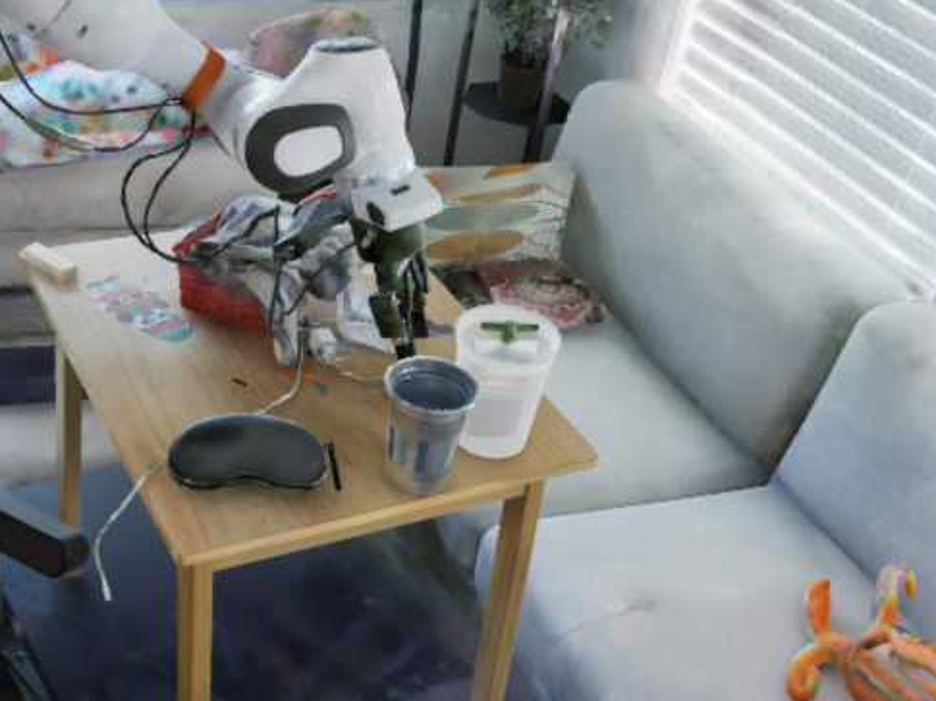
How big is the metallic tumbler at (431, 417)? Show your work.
Physical span ≈ 14.5 cm
Edge pixels: (431, 357), (431, 494)
Span in the image = 494 - 357 = 137 px
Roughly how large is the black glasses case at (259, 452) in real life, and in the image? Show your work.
Physical span ≈ 17.1 cm
Edge pixels: (168, 450), (335, 454)
Span in the image = √((335 - 168)² + (454 - 450)²) = 167 px
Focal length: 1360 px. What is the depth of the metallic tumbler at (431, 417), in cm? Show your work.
Depth = focal length × physical span / span in the image = 1360 × 14.5 / 137 = 143.9 cm
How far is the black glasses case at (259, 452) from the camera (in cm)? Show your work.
Depth = focal length × physical span / span in the image = 1360 × 17.1 / 167 = 139.3 cm
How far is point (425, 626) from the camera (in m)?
2.05
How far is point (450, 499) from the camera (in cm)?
147.0
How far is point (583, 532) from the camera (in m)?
2.25
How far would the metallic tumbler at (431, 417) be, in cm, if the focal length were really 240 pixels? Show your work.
Depth = focal length × physical span / span in the image = 240 × 14.5 / 137 = 25.4 cm
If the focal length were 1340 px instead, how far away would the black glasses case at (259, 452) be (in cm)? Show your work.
Depth = focal length × physical span / span in the image = 1340 × 17.1 / 167 = 137.2 cm
